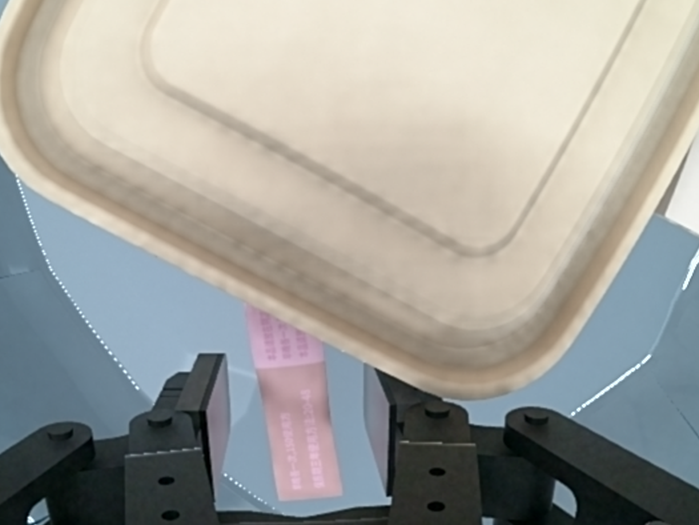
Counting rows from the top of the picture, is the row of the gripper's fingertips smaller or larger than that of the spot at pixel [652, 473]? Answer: The row number is smaller for the gripper's fingertips.
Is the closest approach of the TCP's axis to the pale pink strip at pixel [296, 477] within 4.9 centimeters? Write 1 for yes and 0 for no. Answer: 1
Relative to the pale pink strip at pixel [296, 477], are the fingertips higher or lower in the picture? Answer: The fingertips are higher in the picture.
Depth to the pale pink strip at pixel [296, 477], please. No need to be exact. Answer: Somewhere near 17 centimeters.
